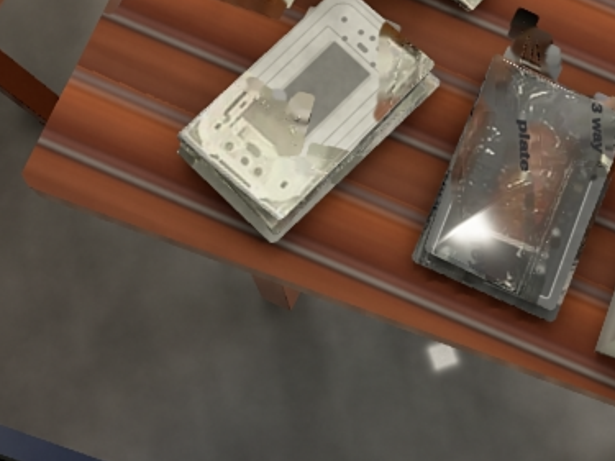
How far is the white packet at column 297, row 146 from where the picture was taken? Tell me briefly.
Roughly 62 centimeters.
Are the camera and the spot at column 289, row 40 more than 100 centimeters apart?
no
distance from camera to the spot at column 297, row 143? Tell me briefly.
Maybe 63 centimeters.
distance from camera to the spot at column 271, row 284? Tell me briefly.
Close to 109 centimeters.
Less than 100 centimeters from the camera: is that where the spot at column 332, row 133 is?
yes
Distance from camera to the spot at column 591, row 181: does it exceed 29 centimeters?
yes
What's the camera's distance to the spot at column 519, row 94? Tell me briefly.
Roughly 65 centimeters.
